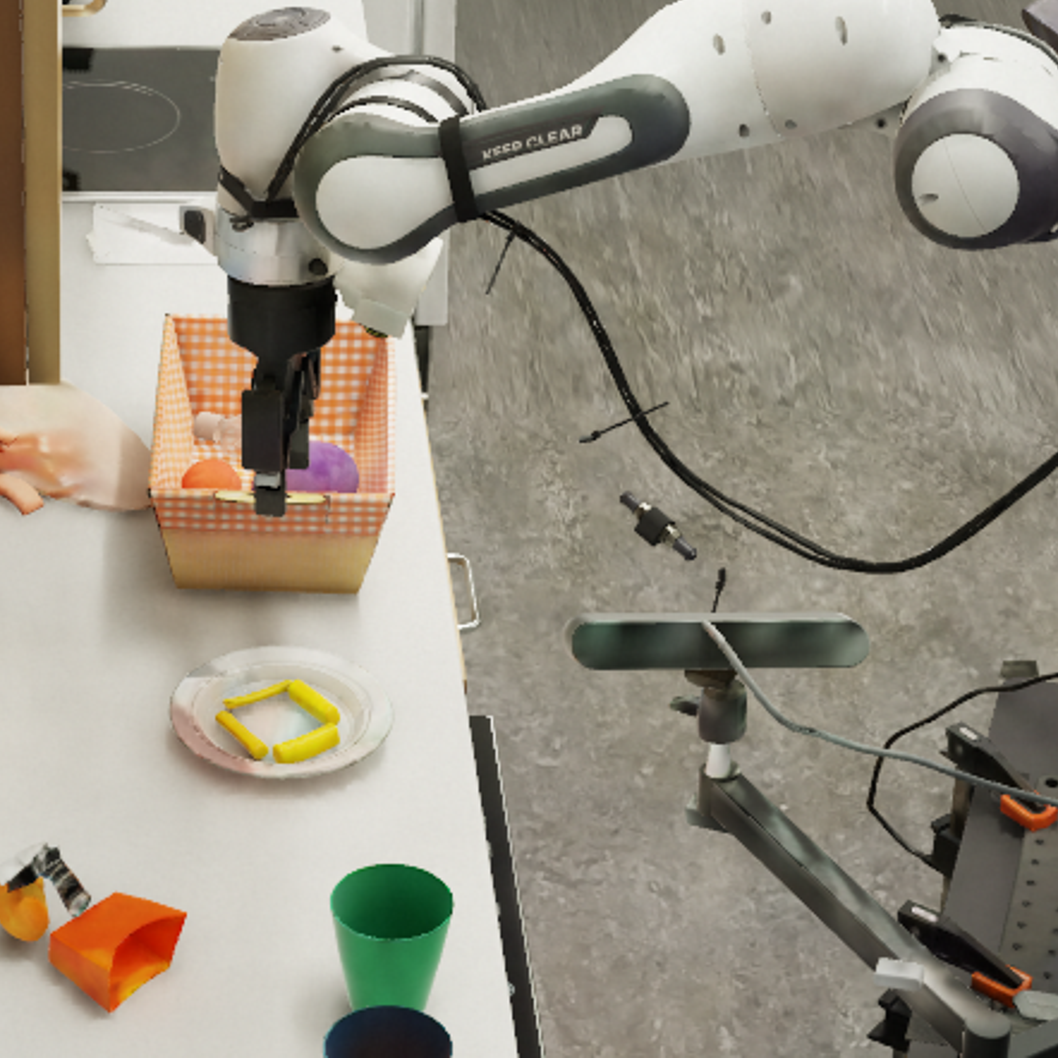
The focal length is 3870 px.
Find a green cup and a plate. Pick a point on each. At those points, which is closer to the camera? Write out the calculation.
Green cup: pixel (398, 929), depth ≈ 251.6 cm
Plate: pixel (216, 673), depth ≈ 277.7 cm
Comparison: 251.6 < 277.7
Closer: green cup
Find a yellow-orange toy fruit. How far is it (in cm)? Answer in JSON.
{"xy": [10, 901], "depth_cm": 250.2}
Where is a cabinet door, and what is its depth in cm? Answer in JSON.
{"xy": [41, 321], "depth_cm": 215.6}
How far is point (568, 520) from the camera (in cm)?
462.5
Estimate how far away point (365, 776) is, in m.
2.710
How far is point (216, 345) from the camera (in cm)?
305.0
